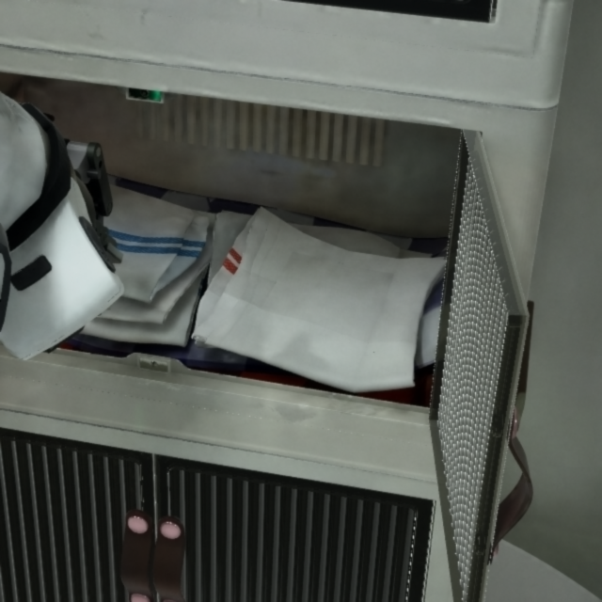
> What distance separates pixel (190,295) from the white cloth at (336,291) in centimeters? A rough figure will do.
Approx. 11 cm.
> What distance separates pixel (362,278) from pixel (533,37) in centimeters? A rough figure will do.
Approx. 29 cm.
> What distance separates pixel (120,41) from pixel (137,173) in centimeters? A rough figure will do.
Approx. 38 cm.
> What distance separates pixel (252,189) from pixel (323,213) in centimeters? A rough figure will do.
Approx. 6 cm.
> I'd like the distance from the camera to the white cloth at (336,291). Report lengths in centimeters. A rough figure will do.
Approx. 88 cm.
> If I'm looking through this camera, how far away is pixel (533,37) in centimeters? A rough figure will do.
Approx. 65 cm.
